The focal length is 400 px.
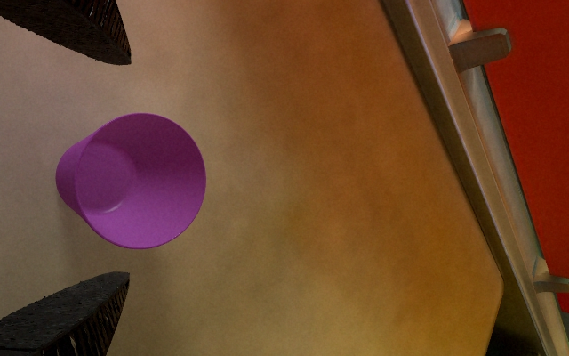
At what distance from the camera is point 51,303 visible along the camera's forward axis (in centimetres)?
14.5

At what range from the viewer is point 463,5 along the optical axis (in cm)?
68.3

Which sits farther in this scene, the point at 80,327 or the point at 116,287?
the point at 116,287

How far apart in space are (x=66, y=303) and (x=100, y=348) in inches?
0.83

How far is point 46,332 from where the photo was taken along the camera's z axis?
0.122m

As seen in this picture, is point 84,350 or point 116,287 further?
point 116,287

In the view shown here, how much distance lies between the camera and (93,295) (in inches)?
6.02

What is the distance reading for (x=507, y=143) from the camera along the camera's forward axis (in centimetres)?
85.8

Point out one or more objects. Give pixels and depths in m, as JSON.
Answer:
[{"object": "purple plastic cup", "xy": [132, 158], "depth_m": 0.304}]

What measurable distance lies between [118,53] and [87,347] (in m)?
0.113

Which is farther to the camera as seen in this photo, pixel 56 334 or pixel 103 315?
pixel 103 315

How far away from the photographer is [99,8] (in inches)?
5.50

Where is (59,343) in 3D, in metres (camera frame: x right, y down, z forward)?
(-0.073, 0.053, 0.128)

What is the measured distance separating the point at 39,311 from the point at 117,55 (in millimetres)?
102

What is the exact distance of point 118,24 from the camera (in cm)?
15.7

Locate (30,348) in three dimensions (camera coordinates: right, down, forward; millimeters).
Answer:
(-72, 48, 112)

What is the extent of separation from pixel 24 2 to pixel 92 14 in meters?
0.021

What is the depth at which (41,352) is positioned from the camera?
0.114m
